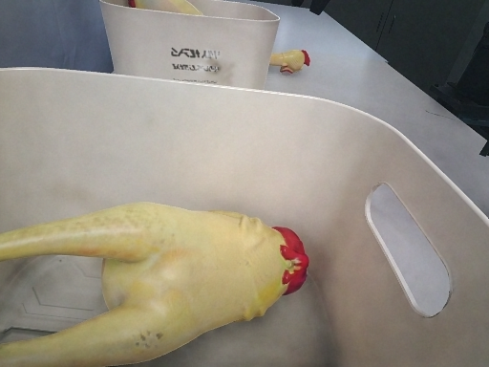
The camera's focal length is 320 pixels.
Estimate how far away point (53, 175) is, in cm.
21.8
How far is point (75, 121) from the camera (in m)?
0.20
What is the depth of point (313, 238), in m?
0.24
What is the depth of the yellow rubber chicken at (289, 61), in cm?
71.0
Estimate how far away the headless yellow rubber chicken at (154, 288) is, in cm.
16.4
